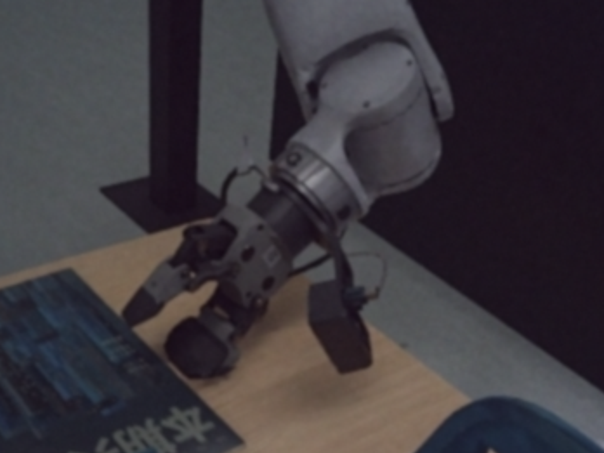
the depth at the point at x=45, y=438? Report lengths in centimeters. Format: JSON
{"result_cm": 53}

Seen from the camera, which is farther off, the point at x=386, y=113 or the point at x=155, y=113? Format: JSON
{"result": "point at x=155, y=113"}

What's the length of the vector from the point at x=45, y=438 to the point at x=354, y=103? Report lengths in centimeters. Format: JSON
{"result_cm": 32}

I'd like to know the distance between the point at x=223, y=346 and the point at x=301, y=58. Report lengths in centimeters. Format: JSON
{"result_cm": 23}

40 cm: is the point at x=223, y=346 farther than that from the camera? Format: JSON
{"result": true}

